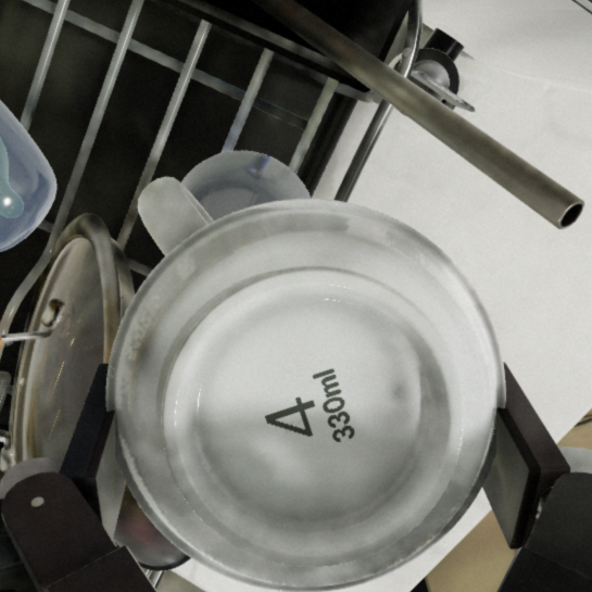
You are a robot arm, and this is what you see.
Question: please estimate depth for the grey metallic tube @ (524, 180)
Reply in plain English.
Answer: The grey metallic tube @ (524, 180) has a depth from the camera of 14.9 cm.

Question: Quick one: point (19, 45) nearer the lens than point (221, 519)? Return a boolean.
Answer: False

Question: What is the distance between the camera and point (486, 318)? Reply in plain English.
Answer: Measured from the camera, point (486, 318) is 13.9 cm away.

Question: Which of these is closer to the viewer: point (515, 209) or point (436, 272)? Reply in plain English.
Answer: Measured from the camera, the closer of point (515, 209) and point (436, 272) is point (436, 272).

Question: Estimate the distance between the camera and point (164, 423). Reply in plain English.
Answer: In camera coordinates, point (164, 423) has a depth of 12.1 cm.

